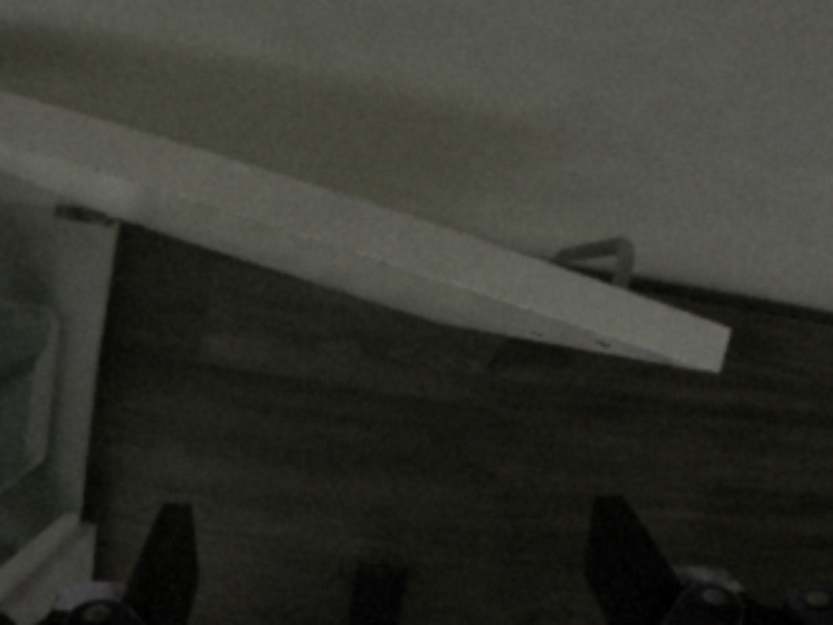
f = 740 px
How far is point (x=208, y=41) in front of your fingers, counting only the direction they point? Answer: About 18.8 cm.
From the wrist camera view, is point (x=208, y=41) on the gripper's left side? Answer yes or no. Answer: Yes.
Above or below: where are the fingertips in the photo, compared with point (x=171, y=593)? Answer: Above.
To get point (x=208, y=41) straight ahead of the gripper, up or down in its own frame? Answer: Up.
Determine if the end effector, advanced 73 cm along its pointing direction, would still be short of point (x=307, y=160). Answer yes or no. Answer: No.
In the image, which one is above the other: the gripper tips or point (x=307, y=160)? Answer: Point (x=307, y=160).
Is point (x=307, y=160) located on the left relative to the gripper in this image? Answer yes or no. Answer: Yes.
